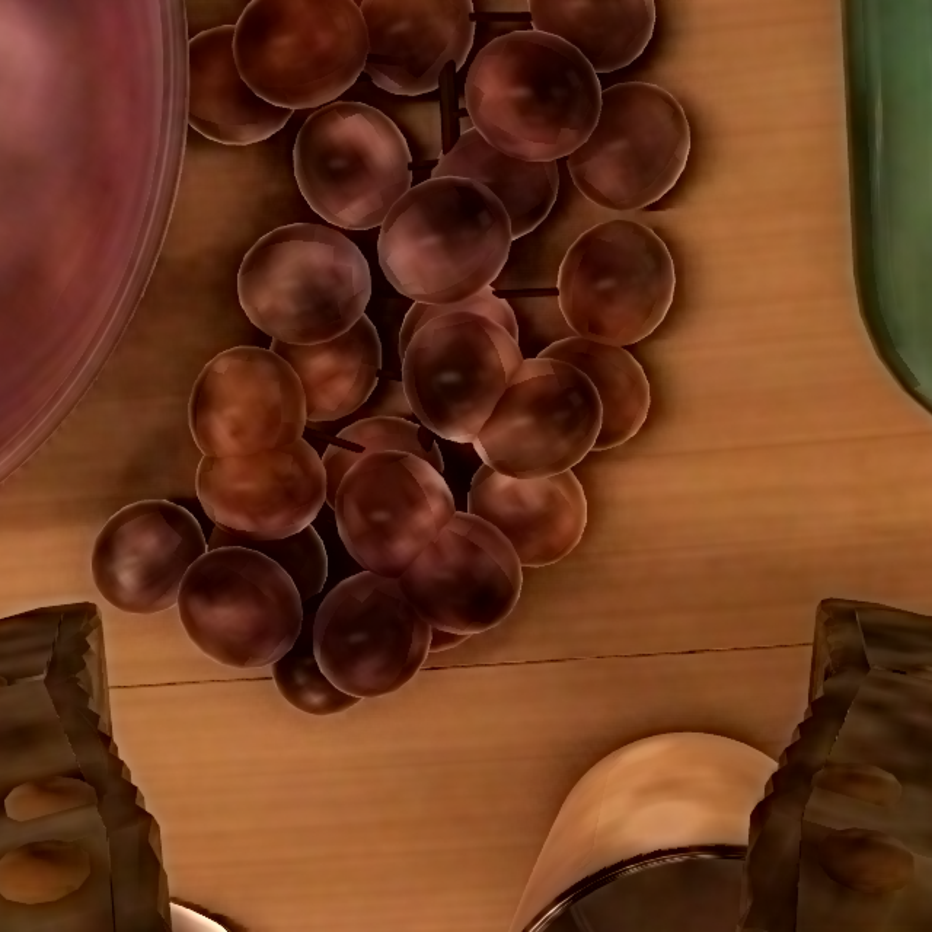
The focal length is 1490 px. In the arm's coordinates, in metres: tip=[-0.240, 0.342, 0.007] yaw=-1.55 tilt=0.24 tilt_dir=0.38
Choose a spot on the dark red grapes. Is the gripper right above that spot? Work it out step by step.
Dark red grapes: pixel (264, 574)
Going straight down, the gripper lands at: (496, 541)
Offset right in the picture ≈ -0.039 m
Offset up in the picture ≈ -0.006 m
Picture right, in the arm's axes = (cos(yaw), sin(yaw)) = (cos(-1.55), sin(-1.55)) = (0.021, -1.000)
Picture up, in the arm's axes = (-sin(yaw), cos(yaw)) = (1.000, 0.021)
Move = offset right × picture right + offset up × picture up = -0.039 × (0.021, -1.000) + (-0.006) × (1.000, 0.021) = (-0.007, 0.039) m
Target = tip + move = (-0.240, 0.342) + (-0.007, 0.039) = (-0.247, 0.381) m
Distance to move = √((-0.007)² + 0.039²) = 0.040 m
Lined up (within 0.02 m)? 0.040 ≥ 0.02, so no
